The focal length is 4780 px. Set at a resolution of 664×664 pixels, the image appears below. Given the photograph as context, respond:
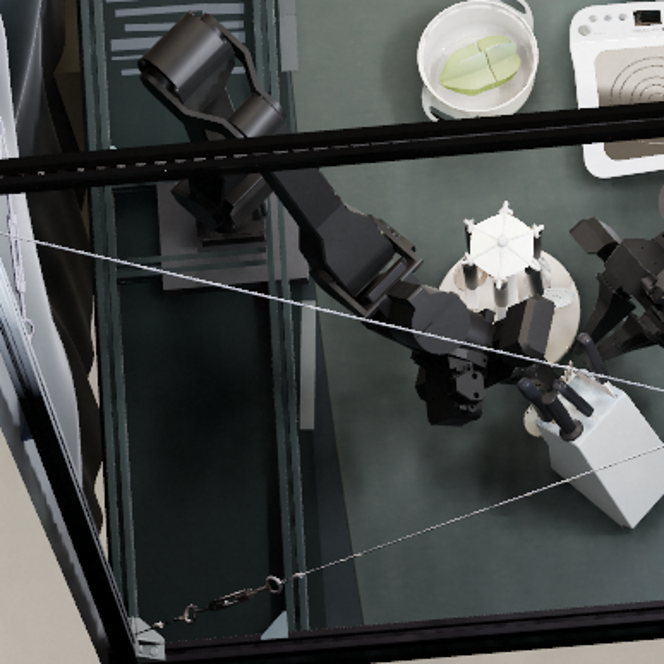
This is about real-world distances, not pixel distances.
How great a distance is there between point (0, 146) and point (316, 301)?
2.724 feet

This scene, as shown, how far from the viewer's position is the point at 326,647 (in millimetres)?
4494

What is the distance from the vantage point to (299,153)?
3.29 meters

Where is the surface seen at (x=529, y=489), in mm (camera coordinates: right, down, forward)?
(188, 150, 4551)

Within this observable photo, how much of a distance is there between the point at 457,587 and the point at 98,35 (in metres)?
0.66

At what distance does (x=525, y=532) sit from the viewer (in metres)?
4.54

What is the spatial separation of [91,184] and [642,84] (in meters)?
1.42

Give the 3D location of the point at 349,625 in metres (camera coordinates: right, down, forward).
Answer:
(0.016, 0.277, 4.520)

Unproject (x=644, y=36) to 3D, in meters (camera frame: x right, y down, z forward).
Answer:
(0.304, -0.288, 4.659)

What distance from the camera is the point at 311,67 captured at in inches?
185.28

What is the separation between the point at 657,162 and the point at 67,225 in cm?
68.7

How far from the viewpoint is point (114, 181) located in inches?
130.28

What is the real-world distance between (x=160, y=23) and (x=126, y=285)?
276 millimetres

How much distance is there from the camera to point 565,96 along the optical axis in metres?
4.68

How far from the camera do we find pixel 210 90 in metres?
4.30

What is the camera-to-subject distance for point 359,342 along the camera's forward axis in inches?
181.50

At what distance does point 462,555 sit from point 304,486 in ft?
0.55

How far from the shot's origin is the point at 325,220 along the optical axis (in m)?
4.33
